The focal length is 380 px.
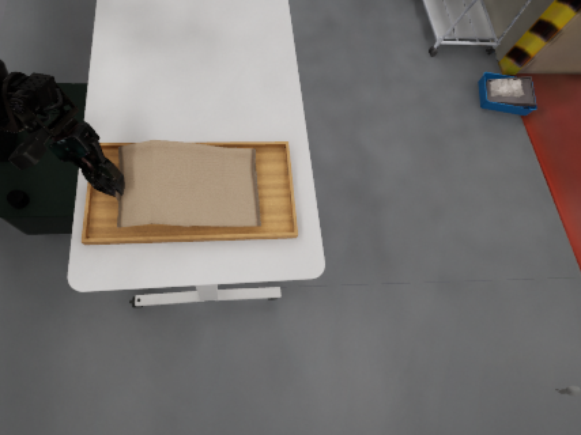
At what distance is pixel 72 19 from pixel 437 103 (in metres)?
2.11

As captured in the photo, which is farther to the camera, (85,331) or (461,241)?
(461,241)

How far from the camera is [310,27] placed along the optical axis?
2292mm

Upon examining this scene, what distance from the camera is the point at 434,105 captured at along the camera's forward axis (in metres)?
2.23

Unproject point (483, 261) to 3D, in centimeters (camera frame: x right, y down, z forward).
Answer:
(91.4, 20.9, 191.9)

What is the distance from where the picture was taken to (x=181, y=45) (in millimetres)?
1096

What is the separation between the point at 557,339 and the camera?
184.0 cm

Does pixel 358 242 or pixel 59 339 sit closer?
pixel 59 339

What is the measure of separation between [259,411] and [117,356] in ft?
1.97

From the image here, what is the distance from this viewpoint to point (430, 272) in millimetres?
1849

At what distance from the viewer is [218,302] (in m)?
1.62

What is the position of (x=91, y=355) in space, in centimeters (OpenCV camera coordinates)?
(-79.0, 54.7, 146.1)

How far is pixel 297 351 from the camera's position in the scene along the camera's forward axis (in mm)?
1612

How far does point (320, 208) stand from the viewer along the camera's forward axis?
1.87 metres

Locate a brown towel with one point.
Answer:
(155, 192)

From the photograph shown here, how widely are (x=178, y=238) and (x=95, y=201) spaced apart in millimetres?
227

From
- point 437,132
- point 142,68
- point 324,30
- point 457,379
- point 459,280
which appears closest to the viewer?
point 142,68

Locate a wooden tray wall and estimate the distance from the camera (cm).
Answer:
[218, 238], 89.0 cm

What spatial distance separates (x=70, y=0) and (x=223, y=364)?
2.16m
